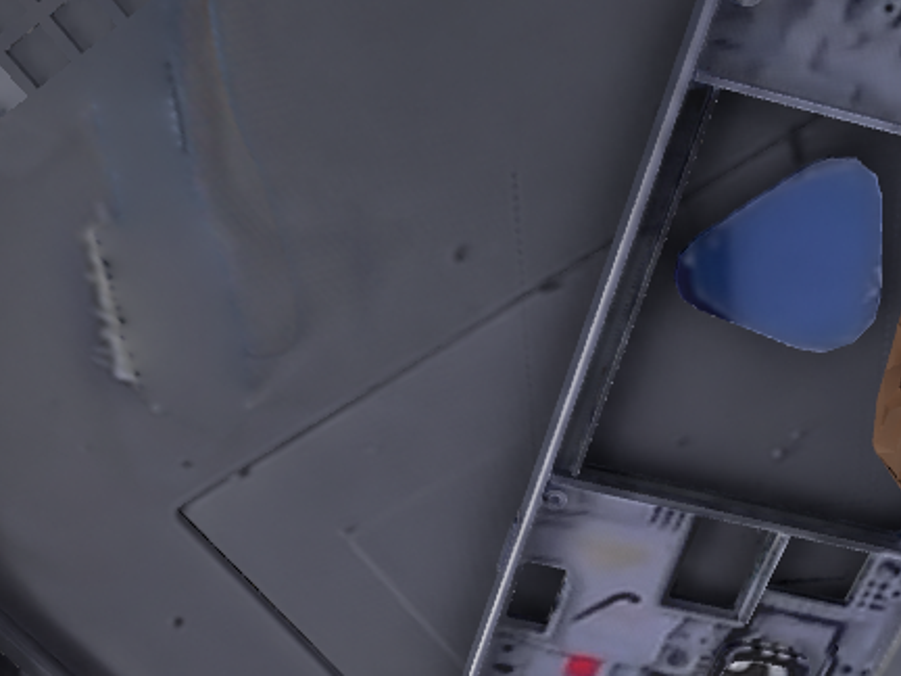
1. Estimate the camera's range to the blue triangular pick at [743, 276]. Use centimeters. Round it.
14
